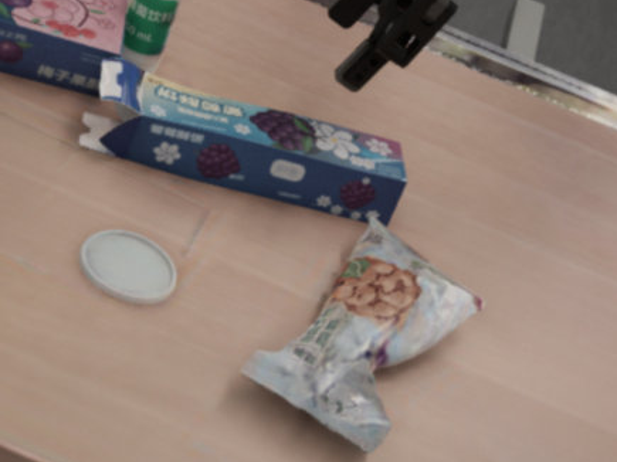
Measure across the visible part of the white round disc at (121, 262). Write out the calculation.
True size: about 7.1 cm
Edge pixels: (83, 243), (174, 289)
Apparent size = sqrt((174 - 83)^2 + (289 - 243)^2) = 102 px
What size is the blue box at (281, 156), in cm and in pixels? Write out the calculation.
True size: about 23.1 cm
Edge pixels: (114, 106), (402, 193)
Apparent size = sqrt((402 - 114)^2 + (193 - 106)^2) = 301 px
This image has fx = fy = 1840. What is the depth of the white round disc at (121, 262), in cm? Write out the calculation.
Depth = focal length * true size / apparent size = 1840 * 7.1 / 102 = 128.1 cm
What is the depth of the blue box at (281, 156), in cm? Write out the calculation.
Depth = focal length * true size / apparent size = 1840 * 23.1 / 301 = 141.2 cm
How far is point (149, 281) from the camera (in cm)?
126.7
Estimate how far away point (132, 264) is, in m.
1.276
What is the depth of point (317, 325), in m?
1.238
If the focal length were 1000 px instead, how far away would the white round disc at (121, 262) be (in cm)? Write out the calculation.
Depth = focal length * true size / apparent size = 1000 * 7.1 / 102 = 69.6 cm
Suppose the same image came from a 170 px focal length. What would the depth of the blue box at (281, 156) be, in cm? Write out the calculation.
Depth = focal length * true size / apparent size = 170 * 23.1 / 301 = 13.0 cm
